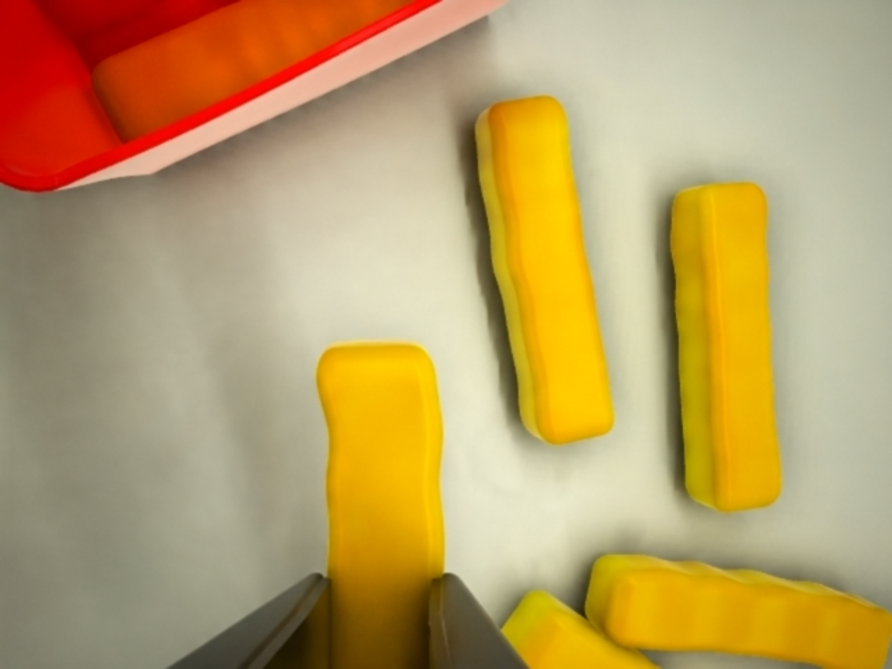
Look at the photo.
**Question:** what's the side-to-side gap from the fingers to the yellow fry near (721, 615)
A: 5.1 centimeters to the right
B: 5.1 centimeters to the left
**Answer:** A

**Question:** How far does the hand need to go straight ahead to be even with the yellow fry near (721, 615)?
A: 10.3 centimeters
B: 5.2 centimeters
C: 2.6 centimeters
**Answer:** C

